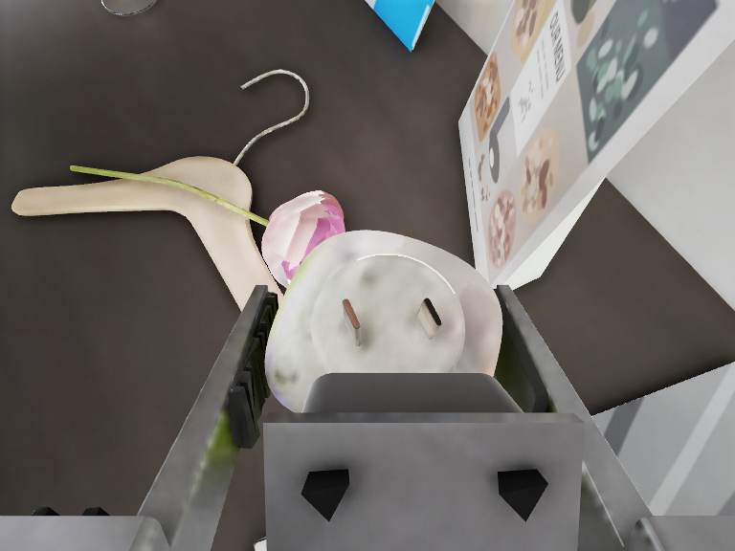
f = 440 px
Is point (682, 270) nearer to the camera than the pink flower near (310, 209), or the other way round?
the pink flower near (310, 209)
Is point (511, 390) nearer to the camera than point (30, 385), or the other way round?
point (511, 390)
Is point (696, 300) nearer to the camera than point (150, 512), or the other way round?
point (150, 512)
Is point (77, 543) nearer to the camera than point (29, 276), or the other way round?
point (77, 543)
how far is it point (29, 276) to the pink flower near (310, 209)
~19.1 cm
dist point (77, 543) to point (511, 390)?
~9.8 cm
